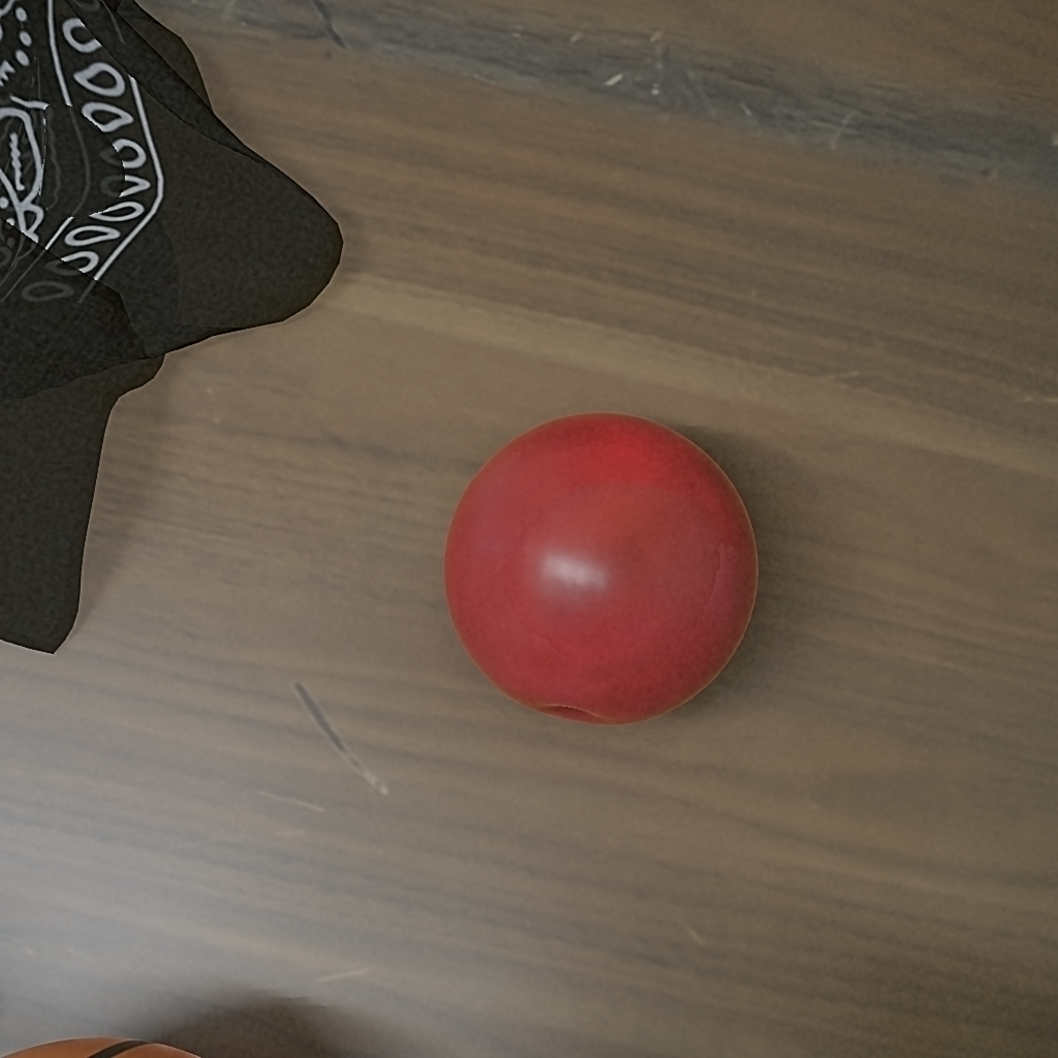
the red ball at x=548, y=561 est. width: 75 mm
